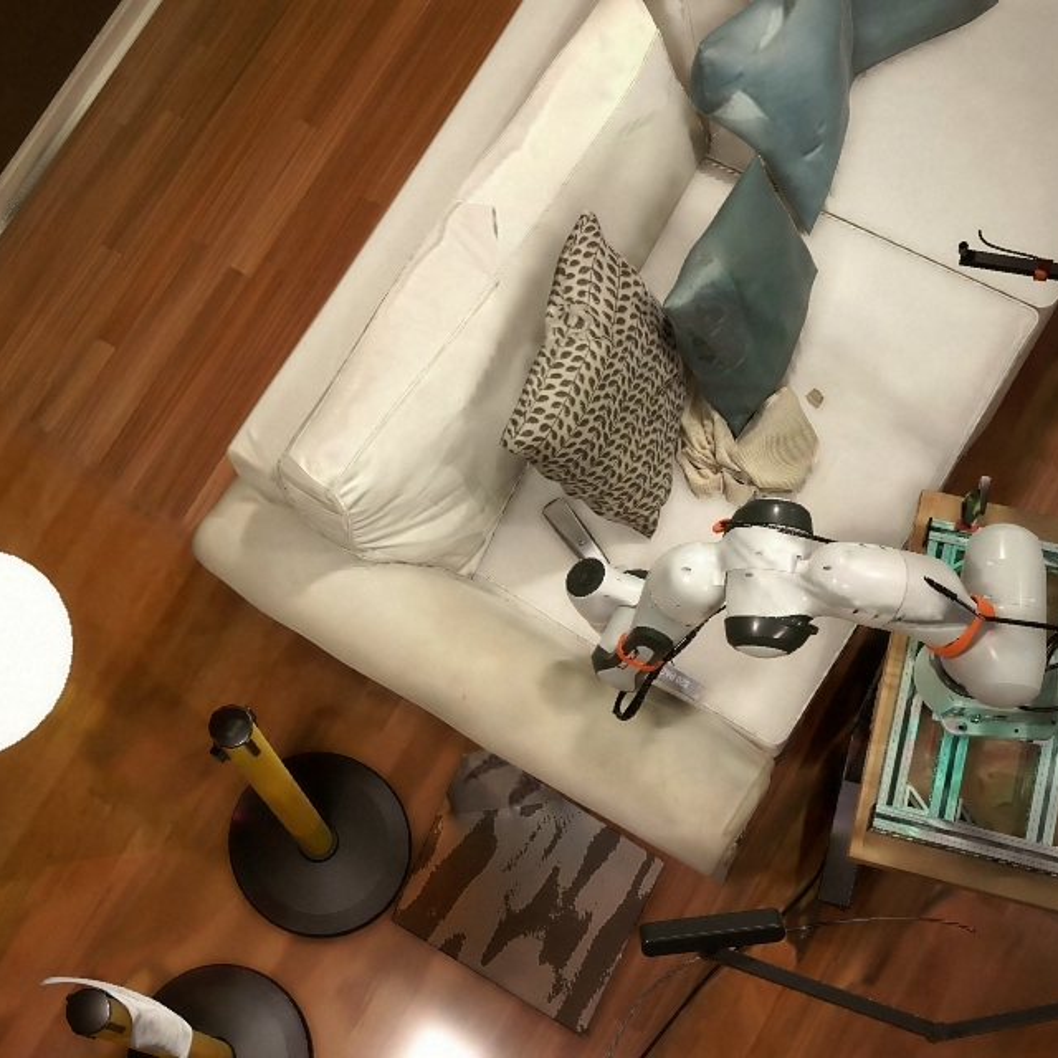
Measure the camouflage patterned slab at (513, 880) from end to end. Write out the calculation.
Physical span ≈ 42.7 cm
Edges: (430, 829), (624, 948)
Apparent span = √((624 − 430)² + (948 − 829)²) = 228 px
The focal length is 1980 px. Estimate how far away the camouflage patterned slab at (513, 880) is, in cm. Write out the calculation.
Distance from the camera = focal length × physical span / apparent span = 1980 × 42.7 / 228 = 370.8 cm
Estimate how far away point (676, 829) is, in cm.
314.8
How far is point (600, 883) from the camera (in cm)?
373.6
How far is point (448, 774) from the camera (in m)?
3.880
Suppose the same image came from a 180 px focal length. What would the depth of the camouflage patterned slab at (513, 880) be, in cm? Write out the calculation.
Distance from the camera = focal length × physical span / apparent span = 180 × 42.7 / 228 = 33.7 cm
